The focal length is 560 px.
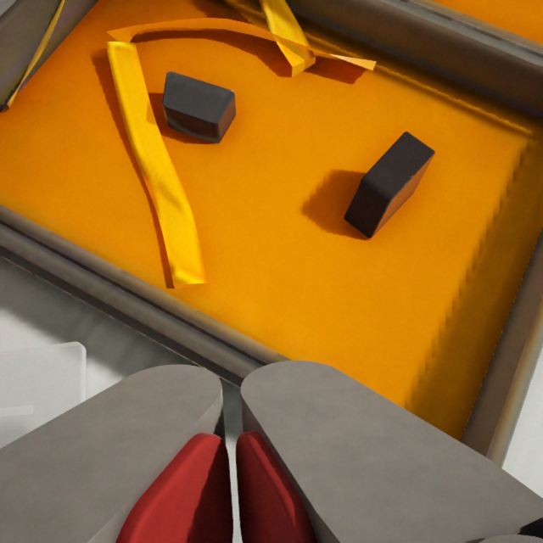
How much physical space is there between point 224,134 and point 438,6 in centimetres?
7.7

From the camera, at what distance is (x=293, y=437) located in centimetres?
8.3

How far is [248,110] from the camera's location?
0.179 m

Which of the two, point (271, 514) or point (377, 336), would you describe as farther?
point (377, 336)

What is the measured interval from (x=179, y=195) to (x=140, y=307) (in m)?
0.041

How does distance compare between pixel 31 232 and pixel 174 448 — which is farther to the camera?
pixel 31 232

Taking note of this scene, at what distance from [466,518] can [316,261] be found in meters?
0.098

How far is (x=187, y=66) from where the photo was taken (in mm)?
186

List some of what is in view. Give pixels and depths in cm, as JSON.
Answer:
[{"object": "dark grey block", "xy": [196, 109], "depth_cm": 16.6}, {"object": "small black block", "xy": [393, 187], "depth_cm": 14.7}]

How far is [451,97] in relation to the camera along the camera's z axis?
7.20 inches

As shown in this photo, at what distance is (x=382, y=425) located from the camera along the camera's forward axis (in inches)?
3.36

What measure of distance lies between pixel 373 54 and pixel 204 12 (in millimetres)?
60

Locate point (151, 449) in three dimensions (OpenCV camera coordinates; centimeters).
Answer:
(-1.7, 2.6, 8.2)

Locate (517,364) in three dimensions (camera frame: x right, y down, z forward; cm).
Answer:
(5.5, 2.1, 12.7)

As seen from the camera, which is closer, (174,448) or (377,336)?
(174,448)

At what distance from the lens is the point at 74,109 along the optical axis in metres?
0.178

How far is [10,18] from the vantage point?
165mm

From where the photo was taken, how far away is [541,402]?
0.507 feet
